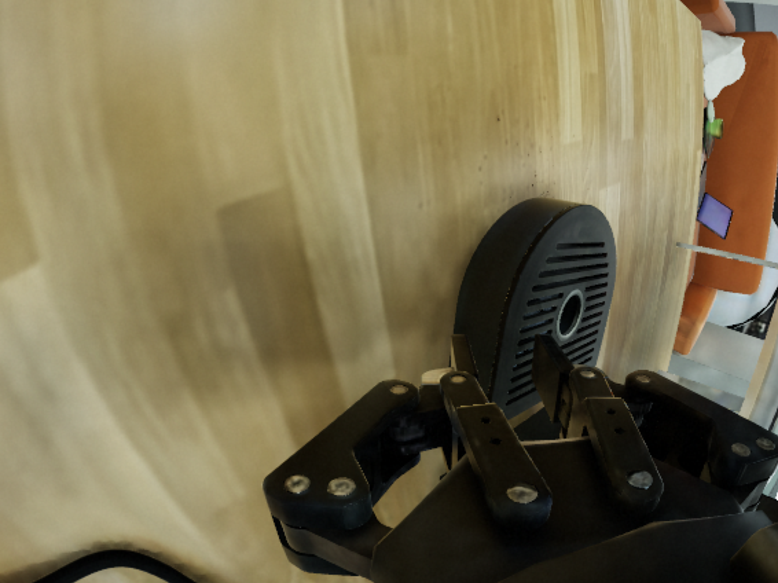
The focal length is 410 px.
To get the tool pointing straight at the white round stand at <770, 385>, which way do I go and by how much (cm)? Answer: right 27.0 cm, down 8.2 cm
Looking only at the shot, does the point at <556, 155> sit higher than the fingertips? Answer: yes
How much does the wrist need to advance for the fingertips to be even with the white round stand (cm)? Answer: about 7.5 cm
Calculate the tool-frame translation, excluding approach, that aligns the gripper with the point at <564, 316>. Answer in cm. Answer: right 6.1 cm, down 1.7 cm
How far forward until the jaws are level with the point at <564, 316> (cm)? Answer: about 9.5 cm
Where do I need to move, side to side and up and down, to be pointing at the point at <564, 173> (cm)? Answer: right 5.0 cm, up 7.8 cm
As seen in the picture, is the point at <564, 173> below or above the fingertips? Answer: above
